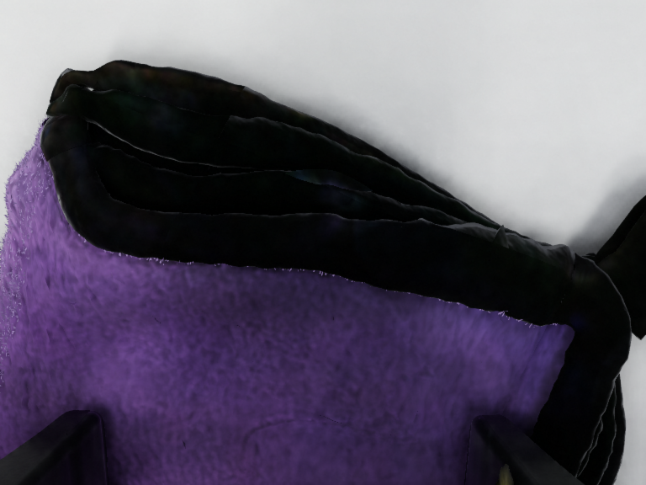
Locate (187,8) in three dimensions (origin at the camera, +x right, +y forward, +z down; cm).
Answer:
(-2.5, 11.7, -4.4)

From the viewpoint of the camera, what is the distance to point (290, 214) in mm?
96

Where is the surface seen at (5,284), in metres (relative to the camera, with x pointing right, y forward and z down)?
(-0.052, 0.102, 0.007)

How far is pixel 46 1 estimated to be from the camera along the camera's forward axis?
11.7cm

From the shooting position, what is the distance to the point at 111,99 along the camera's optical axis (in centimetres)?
9.6

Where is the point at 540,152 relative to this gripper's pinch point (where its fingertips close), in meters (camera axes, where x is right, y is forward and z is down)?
(0.047, 0.011, -0.054)

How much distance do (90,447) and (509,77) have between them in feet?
0.319

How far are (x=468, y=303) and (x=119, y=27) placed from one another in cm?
8.2

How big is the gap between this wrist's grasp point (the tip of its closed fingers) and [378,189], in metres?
0.048

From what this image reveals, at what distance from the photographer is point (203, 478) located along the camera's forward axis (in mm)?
104

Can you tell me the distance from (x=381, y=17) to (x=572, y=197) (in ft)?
0.163

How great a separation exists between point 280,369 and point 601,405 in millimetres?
53

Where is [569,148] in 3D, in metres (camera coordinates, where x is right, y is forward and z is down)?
(0.047, 0.118, -0.018)

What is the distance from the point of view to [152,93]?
0.097 metres

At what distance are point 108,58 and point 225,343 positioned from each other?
59 mm

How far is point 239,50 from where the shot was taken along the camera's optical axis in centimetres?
11.7

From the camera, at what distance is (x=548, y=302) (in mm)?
100

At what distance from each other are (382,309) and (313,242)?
0.054 feet

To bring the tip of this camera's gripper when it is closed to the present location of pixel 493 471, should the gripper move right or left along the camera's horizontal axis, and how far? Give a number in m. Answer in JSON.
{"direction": "right", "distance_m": 0.030}

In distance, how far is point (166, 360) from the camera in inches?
4.06

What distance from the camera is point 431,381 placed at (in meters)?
0.105
